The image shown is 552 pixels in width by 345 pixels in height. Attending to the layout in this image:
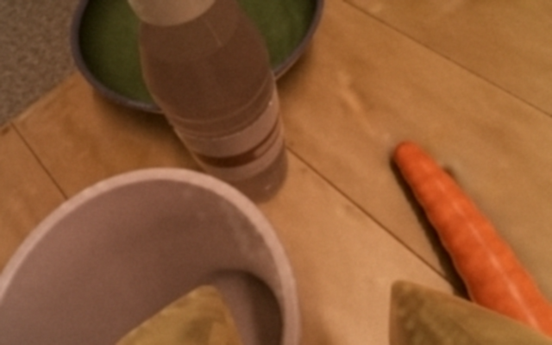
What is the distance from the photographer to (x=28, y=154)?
297 millimetres

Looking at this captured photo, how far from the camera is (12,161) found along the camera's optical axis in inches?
11.66

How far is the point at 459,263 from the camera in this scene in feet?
0.666

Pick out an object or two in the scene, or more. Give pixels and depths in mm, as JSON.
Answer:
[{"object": "orange carrot", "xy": [504, 293], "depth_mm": 183}]

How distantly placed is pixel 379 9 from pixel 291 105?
0.131 m

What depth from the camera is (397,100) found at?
277mm

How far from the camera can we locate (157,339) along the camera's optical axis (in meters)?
0.054

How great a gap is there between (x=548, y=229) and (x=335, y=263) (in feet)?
0.459

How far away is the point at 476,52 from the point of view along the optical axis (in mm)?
288

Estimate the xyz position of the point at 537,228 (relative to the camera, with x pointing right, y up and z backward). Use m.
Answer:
(0.171, -0.036, -0.225)

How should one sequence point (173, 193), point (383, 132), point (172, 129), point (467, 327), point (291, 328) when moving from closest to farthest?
point (467, 327) < point (291, 328) < point (173, 193) < point (383, 132) < point (172, 129)

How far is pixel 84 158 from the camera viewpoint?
0.948 ft

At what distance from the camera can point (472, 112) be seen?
10.43 inches

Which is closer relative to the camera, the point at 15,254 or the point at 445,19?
the point at 15,254

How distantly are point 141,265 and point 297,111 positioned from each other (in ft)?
0.560

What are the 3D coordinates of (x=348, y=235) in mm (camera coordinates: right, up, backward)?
(50, -43, -237)

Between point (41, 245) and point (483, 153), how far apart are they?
0.884 ft

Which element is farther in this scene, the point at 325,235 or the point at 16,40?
the point at 16,40
